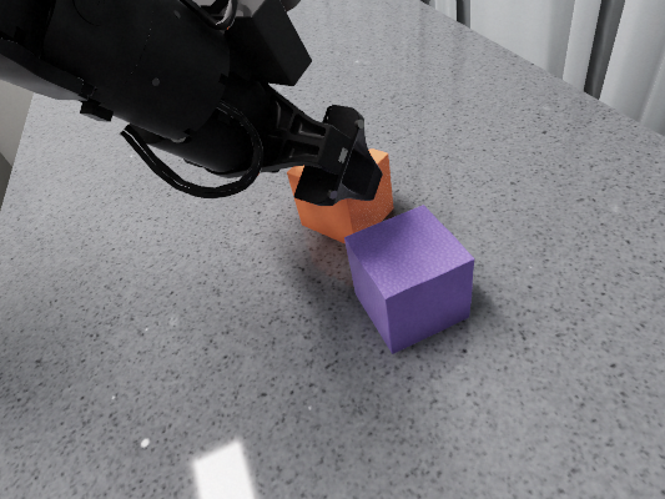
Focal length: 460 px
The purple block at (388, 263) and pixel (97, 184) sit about 38.9cm from each other.
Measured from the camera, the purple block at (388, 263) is 28.4cm away.
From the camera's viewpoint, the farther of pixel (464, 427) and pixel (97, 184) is pixel (97, 184).
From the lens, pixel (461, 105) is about 51.5cm away.
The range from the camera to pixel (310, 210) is 39.1cm.
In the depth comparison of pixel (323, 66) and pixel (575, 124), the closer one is pixel (575, 124).
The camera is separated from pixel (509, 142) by 45.2cm.
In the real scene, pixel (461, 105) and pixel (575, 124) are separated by 12.2cm, point to point.
